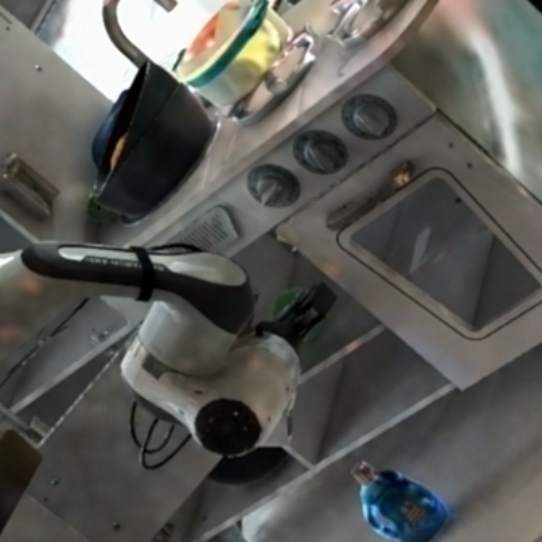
From where the picture was taken, the black bowl seen at (170, 160) is about 2.6 m away.
The z-distance from the camera to the black pan seen at (133, 124) is 2.6 m.
The camera depth at pixel (279, 249) is 3.0 m.
The camera is separated from pixel (470, 357) by 2.6 m.
